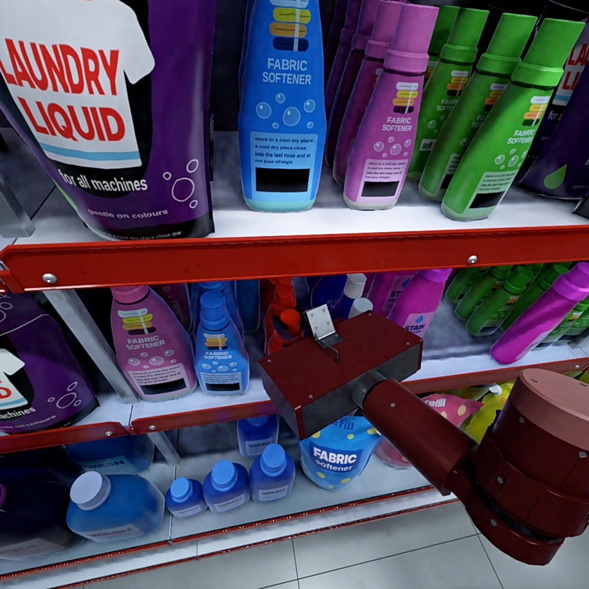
farther from camera: the green bottle near 485,320 or the pink bottle near 157,335?
Answer:
I'd go with the green bottle.
How much farther from the viewer is the blue jug near 98,499 than the point at 561,130?
Answer:
My estimate is 0.129 m.
The point at 493,388 vs the point at 546,70: how much deeper into the scene is the first?
Answer:
The point at 493,388 is farther by 0.394 m.
what's the real distance the point at 491,62 to the green bottle near 485,320
Answer:
Approximately 0.474 m.
Which of the point at 491,62 and the point at 431,532 is at the front, depth-wise?
Answer:
the point at 491,62
